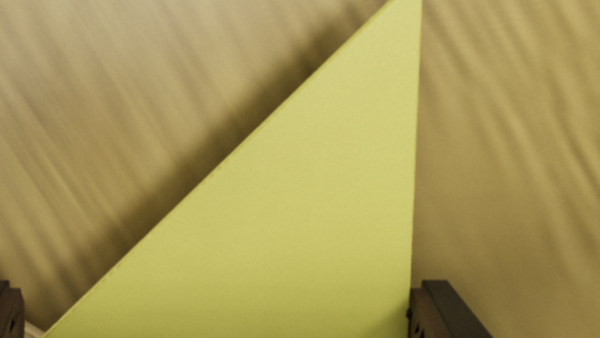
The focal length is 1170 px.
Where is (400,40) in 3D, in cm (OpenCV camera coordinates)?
(1.5, -1.9, 17.2)

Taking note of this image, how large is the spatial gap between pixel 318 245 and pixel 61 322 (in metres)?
0.041

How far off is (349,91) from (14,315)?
6.0 cm

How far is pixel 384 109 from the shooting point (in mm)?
174

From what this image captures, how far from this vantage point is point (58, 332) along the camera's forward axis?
7.02 inches

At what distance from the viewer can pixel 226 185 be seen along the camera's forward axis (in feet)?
0.574

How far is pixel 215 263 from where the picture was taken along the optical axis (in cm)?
17.7

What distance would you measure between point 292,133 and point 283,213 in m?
0.012

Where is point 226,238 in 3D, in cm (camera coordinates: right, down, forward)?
(-1.1, 1.1, 17.7)

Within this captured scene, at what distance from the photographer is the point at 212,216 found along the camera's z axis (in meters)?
0.176

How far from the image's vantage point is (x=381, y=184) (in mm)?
176

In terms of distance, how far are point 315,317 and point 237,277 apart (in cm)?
1.4

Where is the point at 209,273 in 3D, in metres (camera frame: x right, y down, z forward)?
(-0.014, 0.016, 0.178)

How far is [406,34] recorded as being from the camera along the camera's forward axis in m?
0.172

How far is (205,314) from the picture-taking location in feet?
0.587

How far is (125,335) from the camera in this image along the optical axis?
17.9 centimetres

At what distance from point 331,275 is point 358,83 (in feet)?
0.097
